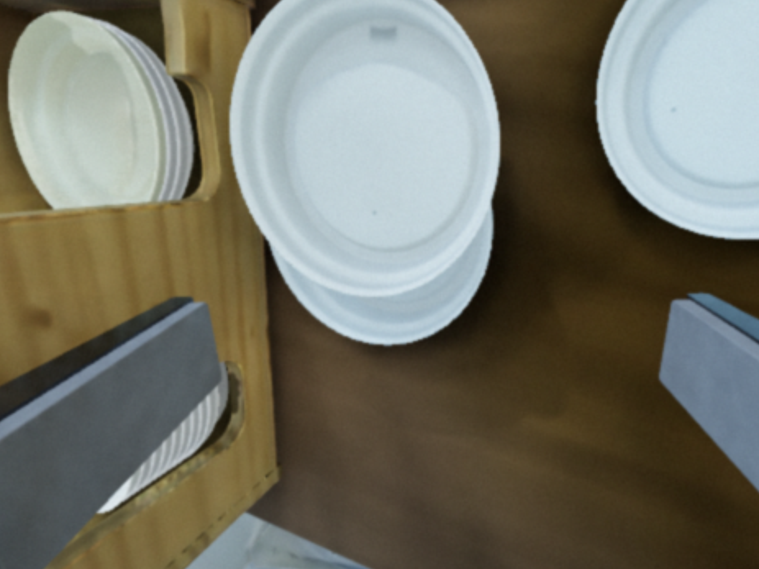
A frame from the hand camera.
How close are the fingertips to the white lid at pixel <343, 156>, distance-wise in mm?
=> 90
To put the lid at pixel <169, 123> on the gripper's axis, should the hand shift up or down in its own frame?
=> up
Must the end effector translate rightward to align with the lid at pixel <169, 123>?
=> no
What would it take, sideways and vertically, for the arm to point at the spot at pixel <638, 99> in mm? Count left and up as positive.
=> [-60, 50]
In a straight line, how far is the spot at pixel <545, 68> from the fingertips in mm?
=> 105
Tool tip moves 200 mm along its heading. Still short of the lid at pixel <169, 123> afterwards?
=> no
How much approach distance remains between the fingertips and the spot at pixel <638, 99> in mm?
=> 69
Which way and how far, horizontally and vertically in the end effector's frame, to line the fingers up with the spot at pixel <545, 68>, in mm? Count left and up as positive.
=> [-33, 60]
